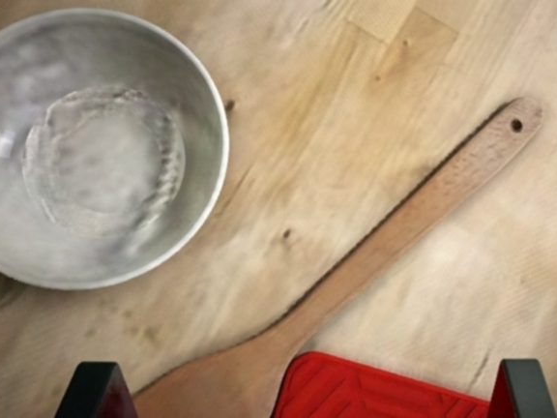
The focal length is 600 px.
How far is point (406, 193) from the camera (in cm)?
36.7
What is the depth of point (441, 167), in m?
0.36
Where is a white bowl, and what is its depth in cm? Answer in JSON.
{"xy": [124, 127], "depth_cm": 34.9}
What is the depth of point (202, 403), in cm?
33.4
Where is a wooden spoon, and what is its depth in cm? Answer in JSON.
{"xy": [227, 383], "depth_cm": 33.4}
